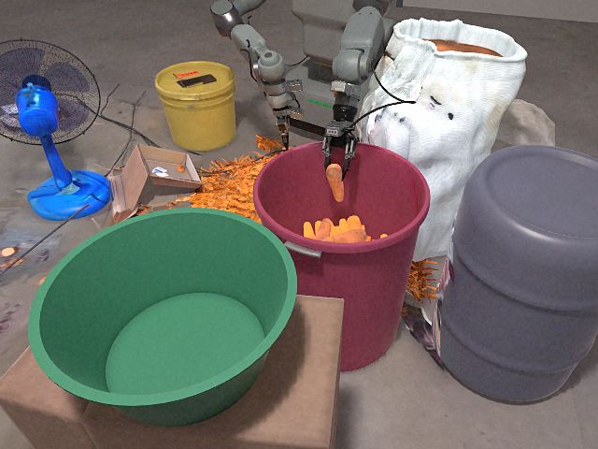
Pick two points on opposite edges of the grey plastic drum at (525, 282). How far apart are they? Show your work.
True size ≈ 68.5 cm
Opposite edges: (476, 390), (584, 153)
Size in the image = √((584 − 476)² + (390 − 153)²) = 260 px
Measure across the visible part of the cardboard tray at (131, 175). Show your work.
True size ≈ 35.2 cm
Opposite edges: (111, 190), (189, 156)
Size in the image = √((189 − 111)² + (190 − 156)²) = 85 px
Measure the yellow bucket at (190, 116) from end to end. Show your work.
True size ≈ 43.7 cm
Opposite edges: (194, 60), (196, 150)
Size in the image = √((196 − 194)² + (150 − 60)²) = 90 px
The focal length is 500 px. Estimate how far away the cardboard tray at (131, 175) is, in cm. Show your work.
Depth = focal length × true size ÷ size in the image = 500 × 35.2 ÷ 85 = 207.1 cm
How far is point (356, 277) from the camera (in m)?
1.170
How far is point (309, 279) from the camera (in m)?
1.189
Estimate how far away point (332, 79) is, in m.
2.263
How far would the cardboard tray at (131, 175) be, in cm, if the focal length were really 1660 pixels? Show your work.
Depth = focal length × true size ÷ size in the image = 1660 × 35.2 ÷ 85 = 687.4 cm
